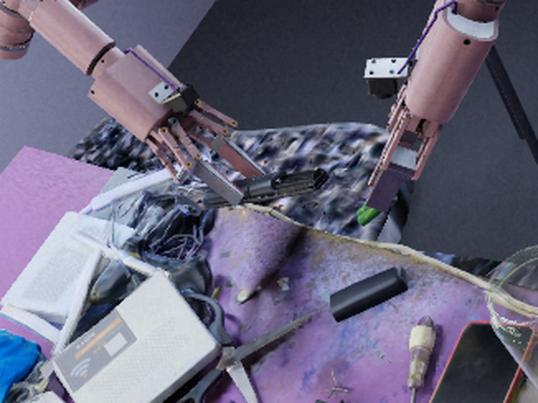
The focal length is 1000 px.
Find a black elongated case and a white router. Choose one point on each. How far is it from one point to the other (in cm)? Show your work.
Black elongated case: at (355, 296), depth ≈ 107.5 cm
White router: at (139, 337), depth ≈ 117.6 cm
Gap in the image plane ≈ 24.4 cm
Depth gap = 117.6 - 107.5 = 10.1 cm
Straight-line distance = √(gap in the image plane² + depth gap²) = √(24.4² + 10.1²) = 26.4 cm
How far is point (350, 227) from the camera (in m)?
2.684
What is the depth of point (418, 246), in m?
2.703
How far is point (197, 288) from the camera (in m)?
1.222
